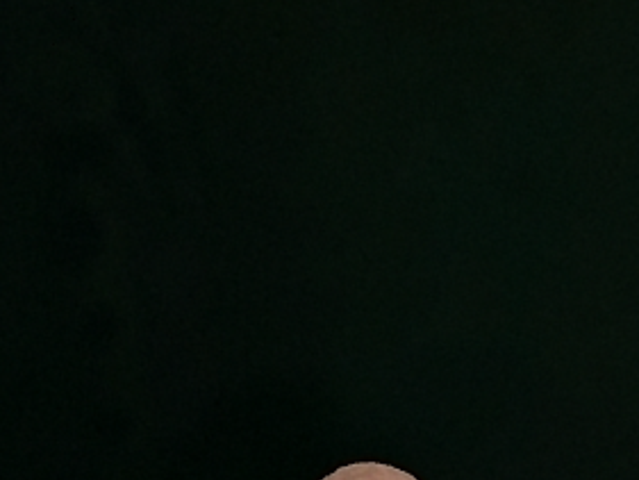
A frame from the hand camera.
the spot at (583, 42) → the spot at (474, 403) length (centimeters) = 5.7
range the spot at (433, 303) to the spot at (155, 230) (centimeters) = 4.2
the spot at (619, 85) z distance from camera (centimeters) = 22.1
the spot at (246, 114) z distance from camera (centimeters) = 20.4
